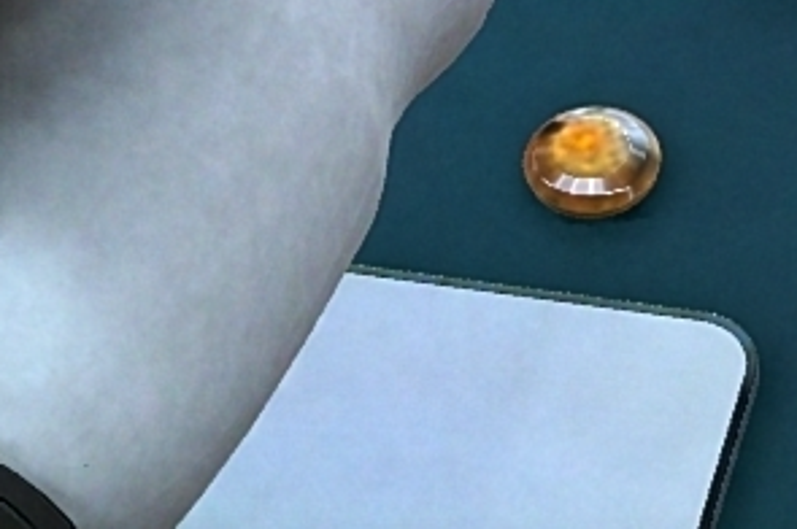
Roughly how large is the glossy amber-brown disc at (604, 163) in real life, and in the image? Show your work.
Physical span ≈ 2.9 cm
Endpoints: (524, 163), (658, 163)
Apparent span = 658 − 524 = 134 px
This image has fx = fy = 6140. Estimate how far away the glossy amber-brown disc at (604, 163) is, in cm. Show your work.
Distance from the camera = focal length × physical span / apparent span = 6140 × 2.9 / 134 = 132.9 cm
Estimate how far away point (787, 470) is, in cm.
129.0
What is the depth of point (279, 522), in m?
1.28
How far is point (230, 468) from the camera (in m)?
1.29
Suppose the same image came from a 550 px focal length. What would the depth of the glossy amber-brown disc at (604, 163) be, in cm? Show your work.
Distance from the camera = focal length × physical span / apparent span = 550 × 2.9 / 134 = 11.9 cm
